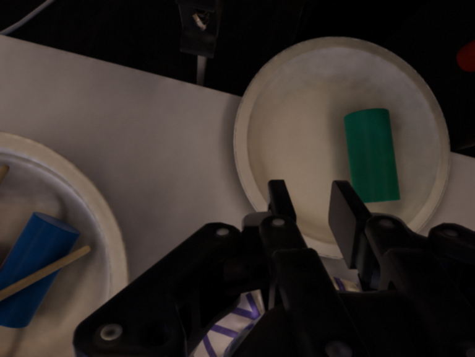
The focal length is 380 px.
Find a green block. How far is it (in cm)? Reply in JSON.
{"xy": [381, 160], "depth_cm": 24.0}
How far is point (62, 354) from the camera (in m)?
0.222
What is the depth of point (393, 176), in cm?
24.2
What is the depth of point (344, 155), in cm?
26.9
